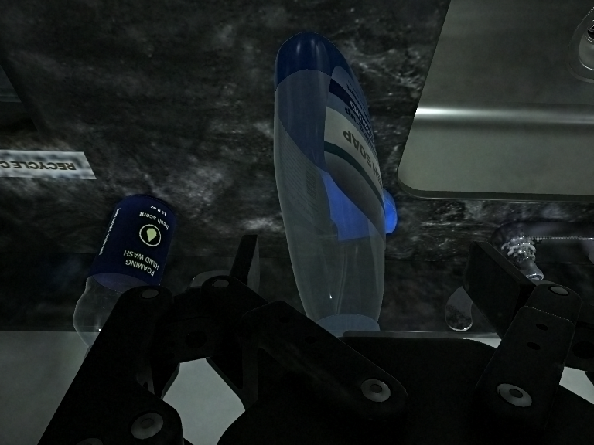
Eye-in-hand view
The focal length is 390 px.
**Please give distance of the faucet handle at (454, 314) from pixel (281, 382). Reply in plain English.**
Approximately 40.7 cm.

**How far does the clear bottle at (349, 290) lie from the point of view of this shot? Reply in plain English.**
It's roughly 17.6 cm from the lens.

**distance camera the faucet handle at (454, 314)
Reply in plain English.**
The faucet handle at (454, 314) sits about 44.1 cm away.

